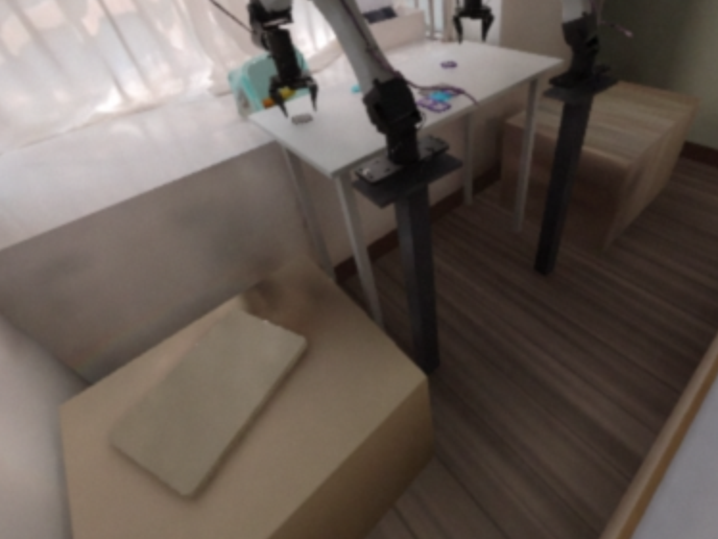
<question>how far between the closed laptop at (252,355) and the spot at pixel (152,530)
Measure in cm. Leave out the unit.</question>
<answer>29.9</answer>
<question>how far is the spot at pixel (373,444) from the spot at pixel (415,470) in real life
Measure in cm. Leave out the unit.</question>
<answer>34.6</answer>
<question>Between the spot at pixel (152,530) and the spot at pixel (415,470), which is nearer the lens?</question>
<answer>spot at pixel (152,530)</answer>
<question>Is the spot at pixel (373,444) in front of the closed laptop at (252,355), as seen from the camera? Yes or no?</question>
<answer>yes</answer>
